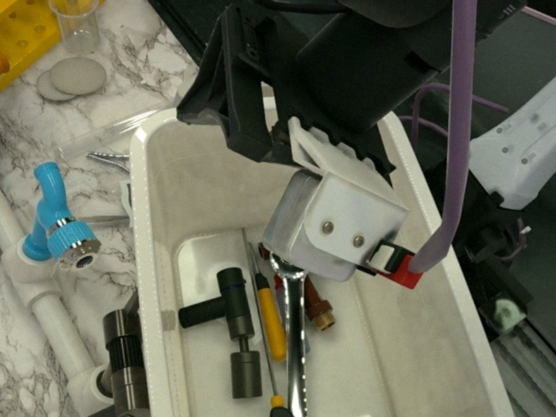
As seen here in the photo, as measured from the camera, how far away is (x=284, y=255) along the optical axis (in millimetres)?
275

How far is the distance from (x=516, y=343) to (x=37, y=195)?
1.738 ft

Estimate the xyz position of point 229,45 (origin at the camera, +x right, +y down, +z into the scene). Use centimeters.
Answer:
(-2.6, -8.7, 33.5)

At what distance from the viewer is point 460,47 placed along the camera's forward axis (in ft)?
0.53

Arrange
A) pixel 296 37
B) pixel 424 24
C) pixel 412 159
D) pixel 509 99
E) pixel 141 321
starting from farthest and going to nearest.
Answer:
pixel 509 99 → pixel 412 159 → pixel 141 321 → pixel 296 37 → pixel 424 24

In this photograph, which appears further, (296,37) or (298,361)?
(298,361)

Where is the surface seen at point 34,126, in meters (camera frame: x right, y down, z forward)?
(-0.282, -0.095, 0.729)

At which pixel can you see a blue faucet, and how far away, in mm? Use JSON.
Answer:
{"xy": [64, 242], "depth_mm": 513}

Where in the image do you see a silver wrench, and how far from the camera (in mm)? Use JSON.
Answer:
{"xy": [294, 403], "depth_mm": 562}

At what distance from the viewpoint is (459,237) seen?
1.735ft

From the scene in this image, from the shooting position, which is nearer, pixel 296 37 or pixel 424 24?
pixel 424 24

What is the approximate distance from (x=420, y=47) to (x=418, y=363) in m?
0.31

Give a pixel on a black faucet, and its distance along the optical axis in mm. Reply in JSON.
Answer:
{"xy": [229, 303], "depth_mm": 586}

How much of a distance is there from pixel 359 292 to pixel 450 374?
0.18 metres

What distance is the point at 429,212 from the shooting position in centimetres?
49.5

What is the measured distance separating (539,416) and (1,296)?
0.54 metres

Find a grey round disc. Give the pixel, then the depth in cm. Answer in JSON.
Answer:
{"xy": [70, 72], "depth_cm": 76.3}

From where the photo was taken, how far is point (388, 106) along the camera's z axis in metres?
0.32

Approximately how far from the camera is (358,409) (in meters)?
0.58

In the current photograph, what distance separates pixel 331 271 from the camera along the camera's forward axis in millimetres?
287

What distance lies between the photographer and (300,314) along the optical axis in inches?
23.47
